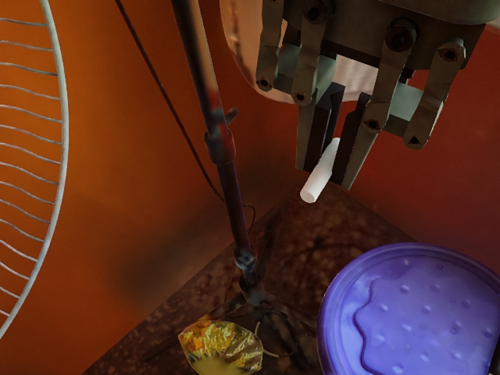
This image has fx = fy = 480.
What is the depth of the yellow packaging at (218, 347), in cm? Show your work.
Physical size ≈ 10.8 cm
Edge pixels: (182, 347), (262, 347)
Size in pixels = 262 − 182 = 80 px
Depth = focal length × physical size ÷ size in pixels = 480 × 10.8 ÷ 80 = 64.8 cm
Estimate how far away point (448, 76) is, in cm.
18.2
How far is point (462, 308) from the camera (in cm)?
52.2
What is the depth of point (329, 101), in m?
0.24
